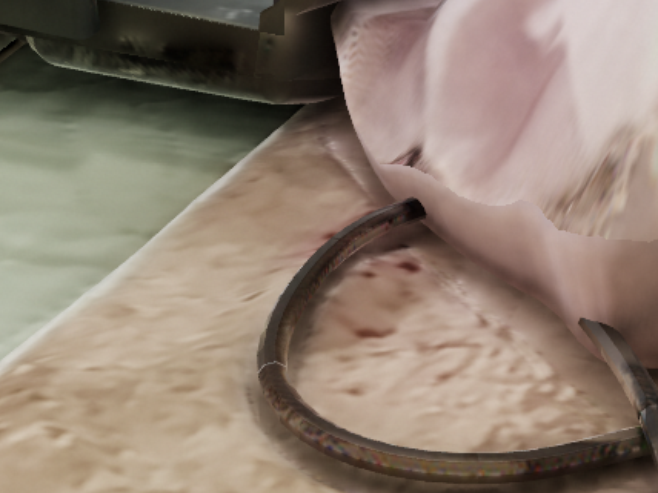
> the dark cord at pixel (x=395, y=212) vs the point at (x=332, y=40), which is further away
The point at (x=332, y=40).
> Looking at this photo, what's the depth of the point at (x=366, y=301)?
24.1 centimetres.
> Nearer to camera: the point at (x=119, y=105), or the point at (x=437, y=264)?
The point at (x=437, y=264).
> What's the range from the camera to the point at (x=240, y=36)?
29.7 centimetres.
